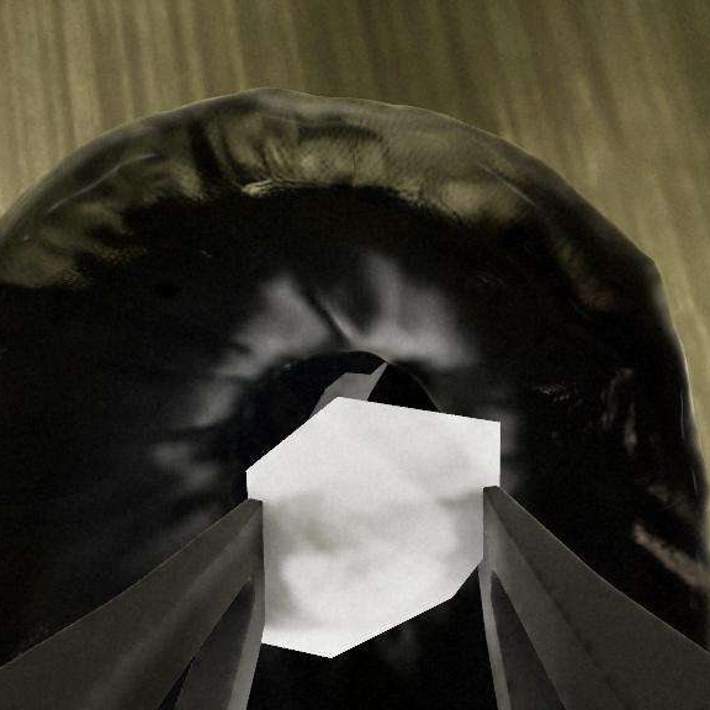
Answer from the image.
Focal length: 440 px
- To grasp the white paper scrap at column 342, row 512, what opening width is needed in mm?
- 39 millimeters
